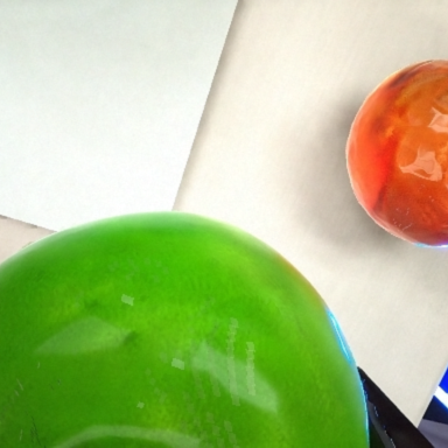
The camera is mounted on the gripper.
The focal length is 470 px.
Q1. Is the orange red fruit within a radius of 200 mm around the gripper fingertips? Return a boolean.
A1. True

